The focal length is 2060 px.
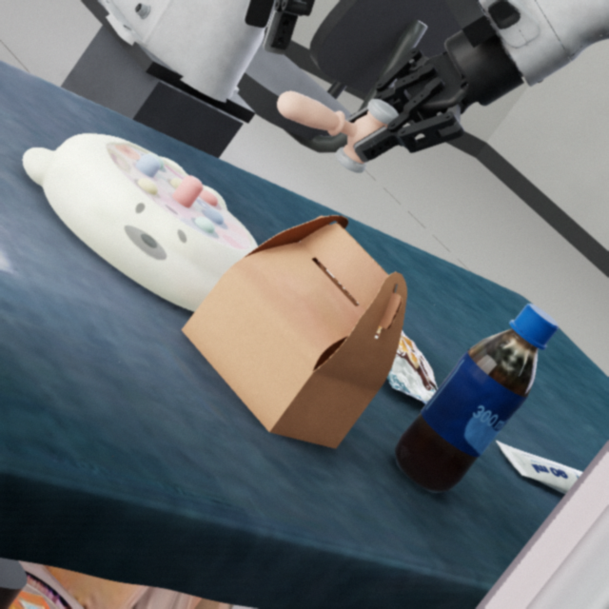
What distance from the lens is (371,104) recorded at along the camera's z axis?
198.2 centimetres

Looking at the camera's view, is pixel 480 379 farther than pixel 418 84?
No

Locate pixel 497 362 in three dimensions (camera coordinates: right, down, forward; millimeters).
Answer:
(146, 44, 1554)

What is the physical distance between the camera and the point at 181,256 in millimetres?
1575

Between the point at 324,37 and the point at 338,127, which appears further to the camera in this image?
the point at 324,37

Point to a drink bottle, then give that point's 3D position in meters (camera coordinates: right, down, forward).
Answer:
(430,450), at (0.096, 0.112, 1.569)

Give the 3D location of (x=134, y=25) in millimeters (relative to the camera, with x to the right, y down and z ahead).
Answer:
(-193, -318, 2338)

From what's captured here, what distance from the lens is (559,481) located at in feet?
5.98

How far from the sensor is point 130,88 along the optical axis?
7.558ft

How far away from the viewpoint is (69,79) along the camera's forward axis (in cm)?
238.1

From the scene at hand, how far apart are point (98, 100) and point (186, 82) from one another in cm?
10.8

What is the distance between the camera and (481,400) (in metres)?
1.56

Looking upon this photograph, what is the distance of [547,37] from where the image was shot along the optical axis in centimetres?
193.1

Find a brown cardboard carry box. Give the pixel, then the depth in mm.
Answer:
[289,377], 1464 mm

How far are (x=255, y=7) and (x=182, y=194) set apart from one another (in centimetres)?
32.4

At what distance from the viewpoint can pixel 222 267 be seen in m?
1.60

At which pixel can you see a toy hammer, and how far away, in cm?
[294,110], 194.8 cm

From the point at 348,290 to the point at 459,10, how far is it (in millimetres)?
509

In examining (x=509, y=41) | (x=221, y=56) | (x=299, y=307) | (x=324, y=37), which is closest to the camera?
(x=299, y=307)

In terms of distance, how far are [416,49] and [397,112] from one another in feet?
0.25
